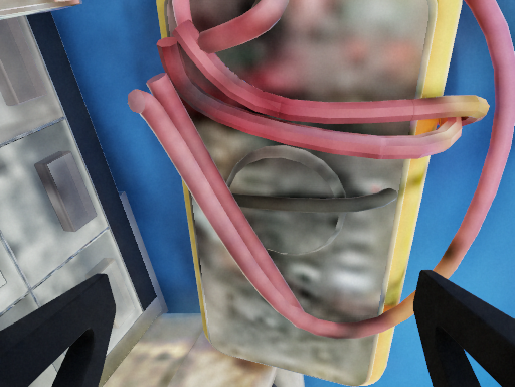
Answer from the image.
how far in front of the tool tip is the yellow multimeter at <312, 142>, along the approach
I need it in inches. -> 0.6 inches
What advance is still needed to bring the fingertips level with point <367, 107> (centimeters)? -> 2.0 centimeters
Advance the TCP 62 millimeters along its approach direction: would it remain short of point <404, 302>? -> No
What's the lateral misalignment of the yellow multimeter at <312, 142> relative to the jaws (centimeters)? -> 1.3 centimeters to the right
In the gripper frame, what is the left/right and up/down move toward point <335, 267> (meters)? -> 0.026 meters to the right, 0.017 meters down
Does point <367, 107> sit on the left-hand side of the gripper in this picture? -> No
